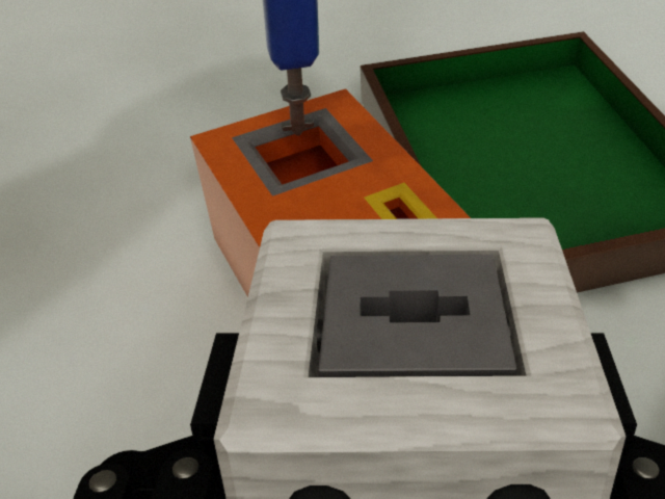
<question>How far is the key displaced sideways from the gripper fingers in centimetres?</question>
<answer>left 4.0 centimetres</answer>
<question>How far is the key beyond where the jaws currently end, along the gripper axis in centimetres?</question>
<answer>16.6 centimetres</answer>
